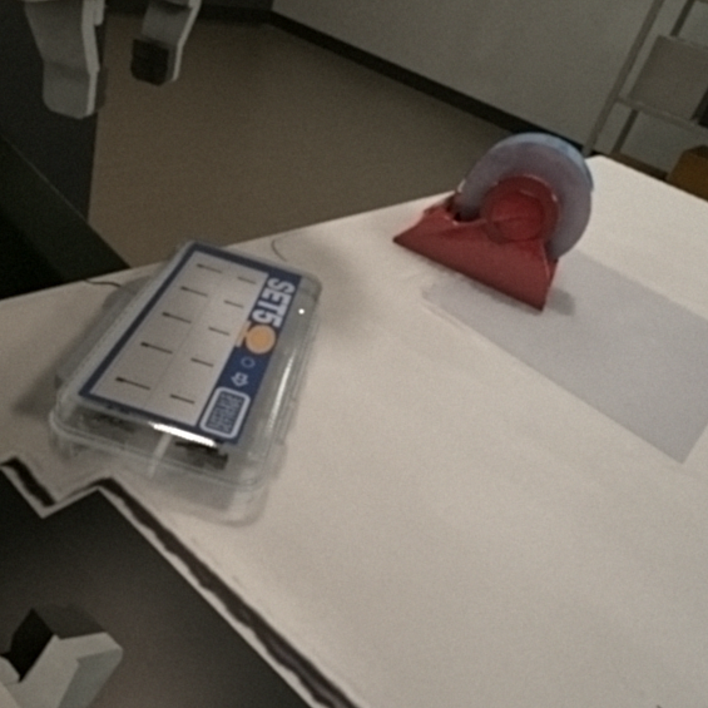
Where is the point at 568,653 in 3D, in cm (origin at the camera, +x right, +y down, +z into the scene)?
(6.2, 8.7, 21.0)

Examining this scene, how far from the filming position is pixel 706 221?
674mm

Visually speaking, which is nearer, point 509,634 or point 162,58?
point 509,634

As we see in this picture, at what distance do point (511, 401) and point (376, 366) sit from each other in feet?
0.206

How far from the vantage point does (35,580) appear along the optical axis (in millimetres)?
176

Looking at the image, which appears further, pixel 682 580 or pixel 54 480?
pixel 682 580

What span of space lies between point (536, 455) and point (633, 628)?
7.6 centimetres

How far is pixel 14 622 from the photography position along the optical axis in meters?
0.166

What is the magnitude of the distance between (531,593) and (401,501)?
0.162 ft

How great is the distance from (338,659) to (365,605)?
0.020 m

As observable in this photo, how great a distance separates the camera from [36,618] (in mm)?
133

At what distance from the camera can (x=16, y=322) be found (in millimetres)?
257

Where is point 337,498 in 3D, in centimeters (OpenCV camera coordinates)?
(-0.6, 4.8, 23.3)

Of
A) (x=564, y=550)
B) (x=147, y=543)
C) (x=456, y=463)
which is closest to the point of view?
(x=147, y=543)

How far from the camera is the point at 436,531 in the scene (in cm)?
23.4

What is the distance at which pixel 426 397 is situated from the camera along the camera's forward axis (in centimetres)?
29.6

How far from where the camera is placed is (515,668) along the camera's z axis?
0.200 metres
